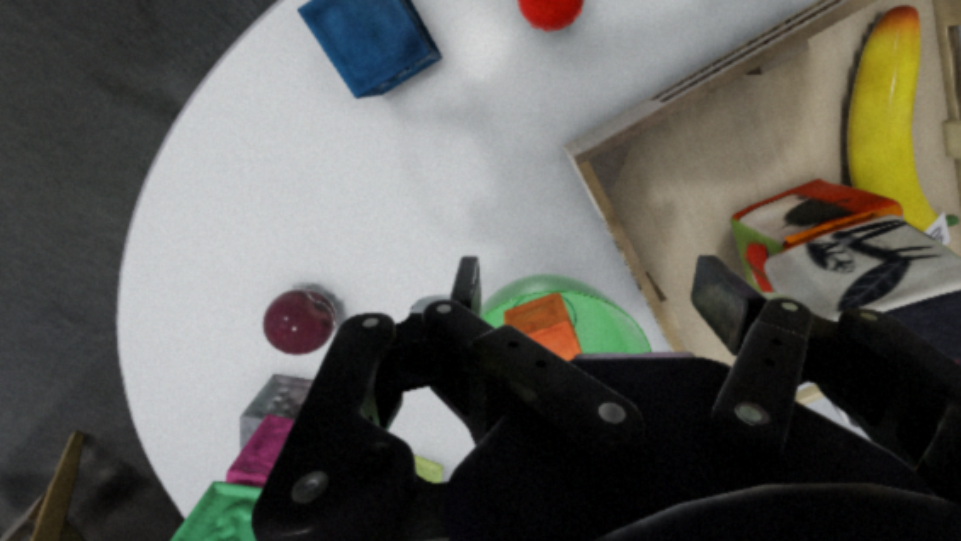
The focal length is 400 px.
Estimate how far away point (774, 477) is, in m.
0.068
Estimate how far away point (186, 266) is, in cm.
33.7
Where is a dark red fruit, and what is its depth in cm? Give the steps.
Pixel: (315, 317)
Endpoints: (299, 289), (299, 355)
Span in the image = 355 − 289 = 66 px
Actual span ≈ 5.2 cm
Depth = focal length × actual span / span in the image = 400 × 5.2 / 66 = 31.5 cm
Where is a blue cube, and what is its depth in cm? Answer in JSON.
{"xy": [368, 38], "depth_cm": 23.5}
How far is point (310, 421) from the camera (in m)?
0.075
